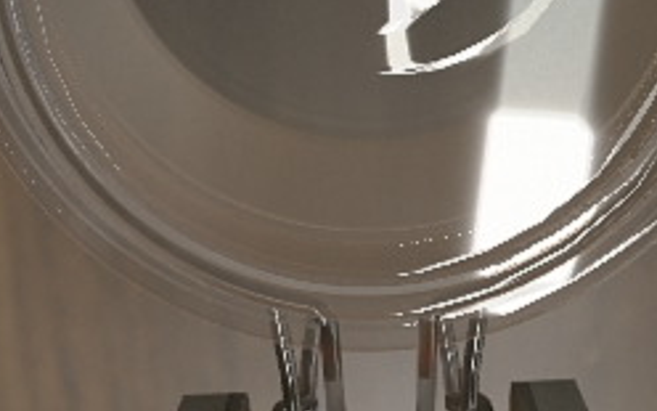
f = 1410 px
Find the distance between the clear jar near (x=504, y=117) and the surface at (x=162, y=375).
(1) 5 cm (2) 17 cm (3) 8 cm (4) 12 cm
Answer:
4
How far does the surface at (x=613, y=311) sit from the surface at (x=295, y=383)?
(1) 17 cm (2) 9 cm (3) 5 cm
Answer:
2
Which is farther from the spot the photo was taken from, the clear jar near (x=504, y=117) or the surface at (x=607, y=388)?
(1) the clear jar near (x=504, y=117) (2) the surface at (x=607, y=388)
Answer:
2
